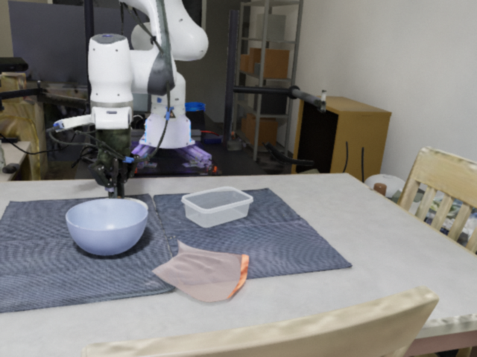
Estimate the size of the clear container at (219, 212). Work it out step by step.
True size ≈ 15.8 cm
Opposite edges: (185, 213), (252, 198)
Apparent size = sqrt((252 - 185)^2 + (213 - 198)^2) = 69 px
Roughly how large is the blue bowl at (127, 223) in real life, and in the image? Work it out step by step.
True size ≈ 13.6 cm
Opposite edges: (68, 227), (145, 227)
Apparent size = 145 - 68 = 77 px
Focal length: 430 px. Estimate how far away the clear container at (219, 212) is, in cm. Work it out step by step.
Depth = focal length * true size / apparent size = 430 * 15.8 / 69 = 98.5 cm
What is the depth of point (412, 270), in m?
0.835
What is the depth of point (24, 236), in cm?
85.7
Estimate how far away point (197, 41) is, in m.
1.281
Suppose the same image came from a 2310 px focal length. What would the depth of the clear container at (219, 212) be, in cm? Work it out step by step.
Depth = focal length * true size / apparent size = 2310 * 15.8 / 69 = 529.0 cm
